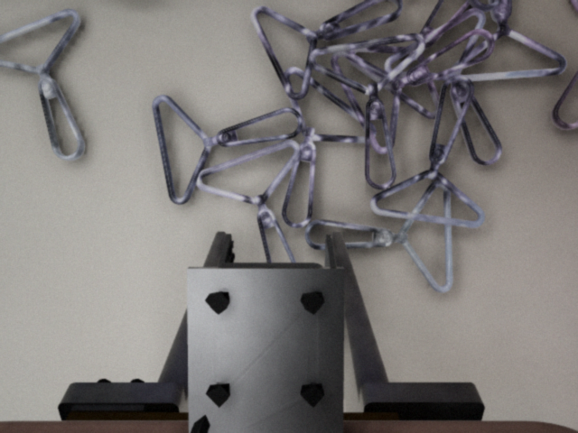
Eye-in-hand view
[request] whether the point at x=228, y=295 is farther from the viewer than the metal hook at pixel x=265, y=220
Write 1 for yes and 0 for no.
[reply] 0
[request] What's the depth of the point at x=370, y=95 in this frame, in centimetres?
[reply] 20.1 cm
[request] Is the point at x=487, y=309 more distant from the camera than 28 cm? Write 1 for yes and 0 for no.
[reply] 0
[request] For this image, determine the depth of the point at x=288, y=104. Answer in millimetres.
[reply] 215 mm
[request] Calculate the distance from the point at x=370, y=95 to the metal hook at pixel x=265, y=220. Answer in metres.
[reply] 0.069 m
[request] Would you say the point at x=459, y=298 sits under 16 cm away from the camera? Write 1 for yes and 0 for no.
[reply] 0
